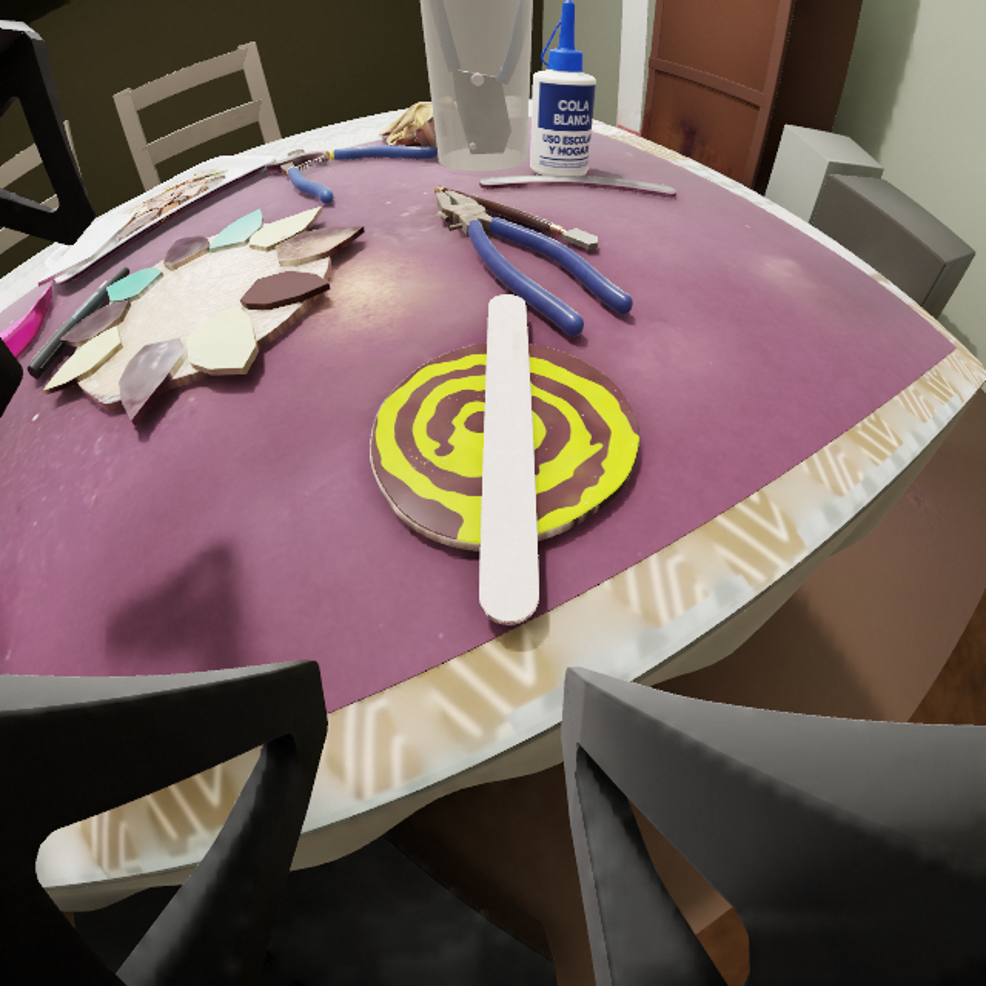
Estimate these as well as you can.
the white nail file at pixel (x=499, y=552) distance from viewpoint = 164mm.
width of the white nail file at pixel (x=499, y=552) = 19mm.
nearer item, the brown petal at pixel (x=304, y=287) vs the white glue bottle at pixel (x=553, y=107) = The brown petal.
